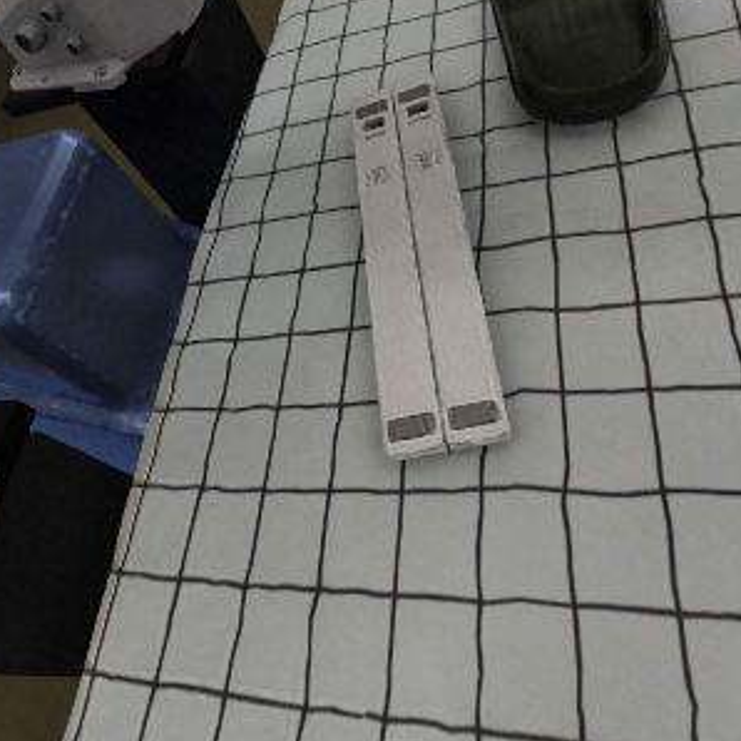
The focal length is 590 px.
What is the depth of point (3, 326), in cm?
43.0
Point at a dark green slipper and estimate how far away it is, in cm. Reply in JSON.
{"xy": [605, 11], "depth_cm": 37.5}
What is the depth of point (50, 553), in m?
0.385
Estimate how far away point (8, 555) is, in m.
0.357
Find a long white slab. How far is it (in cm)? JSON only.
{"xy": [431, 234], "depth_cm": 32.5}
